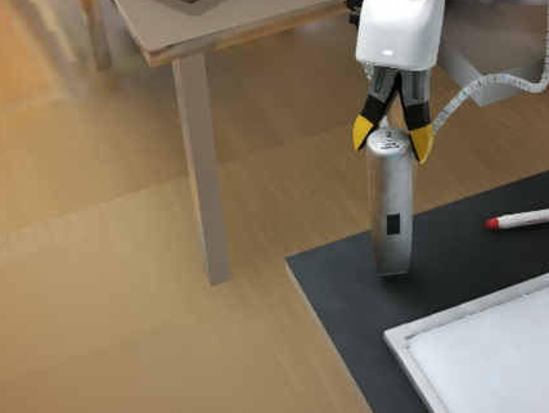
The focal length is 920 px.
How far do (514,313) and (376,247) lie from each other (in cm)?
18.5

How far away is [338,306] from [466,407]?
0.677ft

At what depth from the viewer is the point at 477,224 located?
1233mm

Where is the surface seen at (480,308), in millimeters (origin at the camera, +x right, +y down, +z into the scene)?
(249, 123, 1114)

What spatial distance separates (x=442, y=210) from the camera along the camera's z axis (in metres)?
1.256

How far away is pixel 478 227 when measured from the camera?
1.230 metres

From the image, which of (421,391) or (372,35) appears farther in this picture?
(421,391)

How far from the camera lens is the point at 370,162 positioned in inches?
40.50

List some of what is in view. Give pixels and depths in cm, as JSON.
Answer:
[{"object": "grey metallic cylinder", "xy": [394, 251], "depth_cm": 111.5}]

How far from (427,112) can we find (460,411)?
0.331 m

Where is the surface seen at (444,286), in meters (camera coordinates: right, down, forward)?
(0.213, 0.100, 1.158)

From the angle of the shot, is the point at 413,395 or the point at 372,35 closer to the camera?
the point at 372,35

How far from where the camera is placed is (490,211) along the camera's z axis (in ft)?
4.101

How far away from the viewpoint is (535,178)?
4.244ft

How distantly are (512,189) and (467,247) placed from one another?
133 mm

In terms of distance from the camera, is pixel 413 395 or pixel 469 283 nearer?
pixel 413 395

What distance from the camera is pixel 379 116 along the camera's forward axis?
3.373 ft

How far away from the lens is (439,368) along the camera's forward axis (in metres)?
1.057
